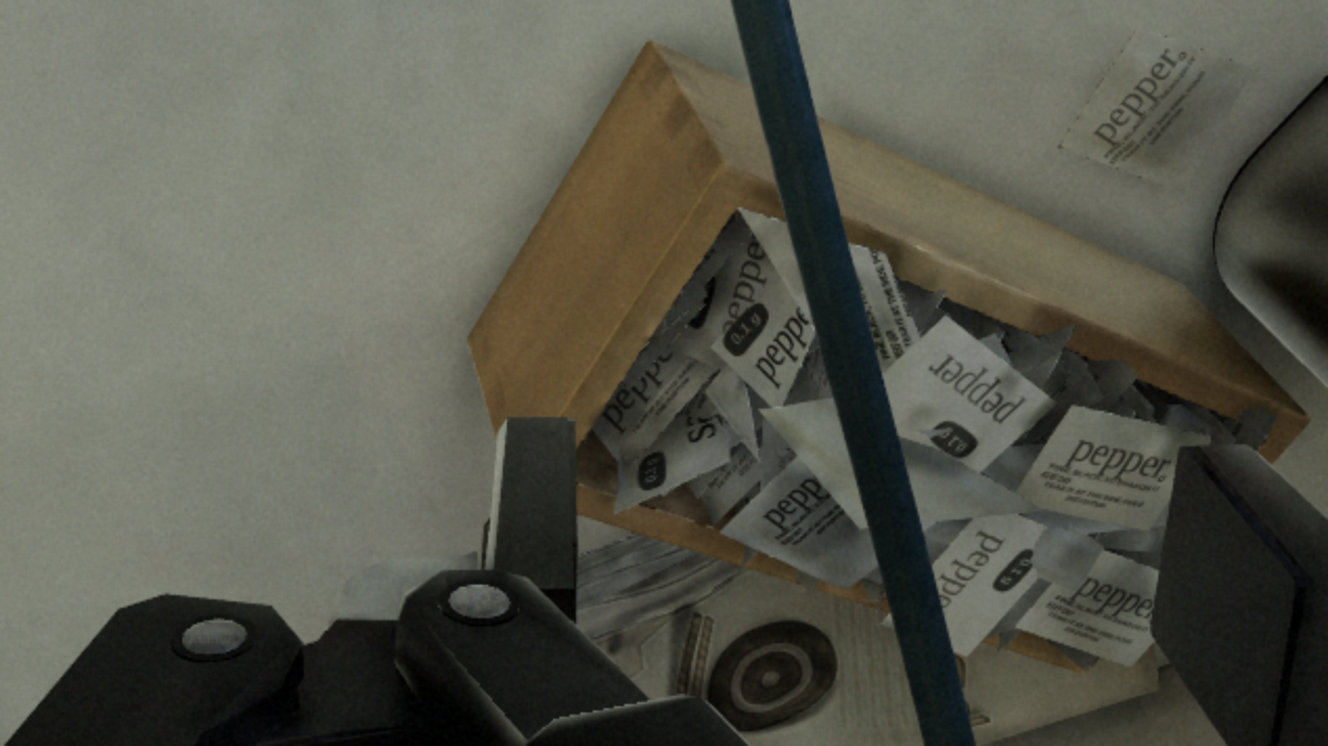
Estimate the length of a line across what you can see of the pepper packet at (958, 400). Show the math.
Real size ≈ 2.5 cm
Endpoints: (925, 443), (996, 354)
Size in the image = √((996 - 925)² + (443 - 354)²) = 114 px
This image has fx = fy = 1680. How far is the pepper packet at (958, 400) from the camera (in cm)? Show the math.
Distance from the camera = focal length × real size / size in the image = 1680 × 2.5 / 114 = 36.8 cm
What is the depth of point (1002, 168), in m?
0.424
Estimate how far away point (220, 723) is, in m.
0.106
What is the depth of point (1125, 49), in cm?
41.0
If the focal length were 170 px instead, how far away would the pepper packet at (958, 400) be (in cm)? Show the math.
Distance from the camera = focal length × real size / size in the image = 170 × 2.5 / 114 = 3.7 cm
